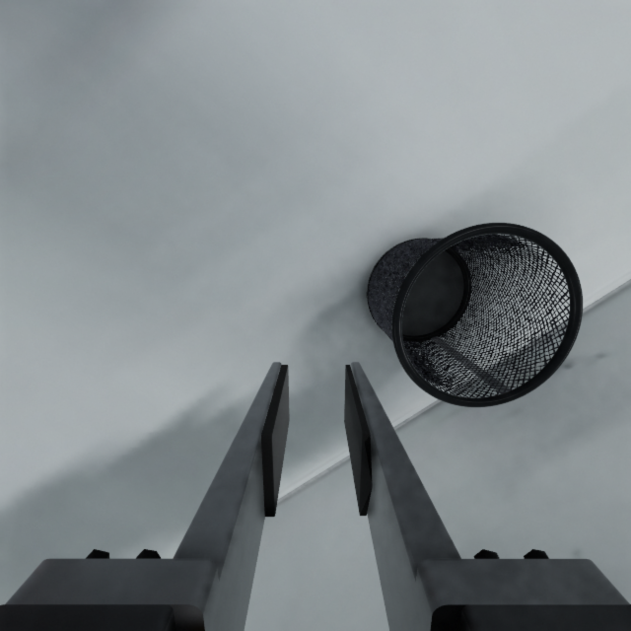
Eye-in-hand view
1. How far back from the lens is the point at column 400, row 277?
16.6 cm.
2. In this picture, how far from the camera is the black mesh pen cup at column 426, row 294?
24.1 cm.
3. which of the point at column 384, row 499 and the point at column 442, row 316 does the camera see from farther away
The point at column 442, row 316.
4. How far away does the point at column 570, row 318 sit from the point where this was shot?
14.9 cm.
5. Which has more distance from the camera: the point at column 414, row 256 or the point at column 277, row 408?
The point at column 414, row 256.
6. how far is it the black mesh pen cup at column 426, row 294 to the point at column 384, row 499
19.7 cm.
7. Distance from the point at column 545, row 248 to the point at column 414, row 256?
6.0 cm.
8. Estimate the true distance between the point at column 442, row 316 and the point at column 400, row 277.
10.1 cm.
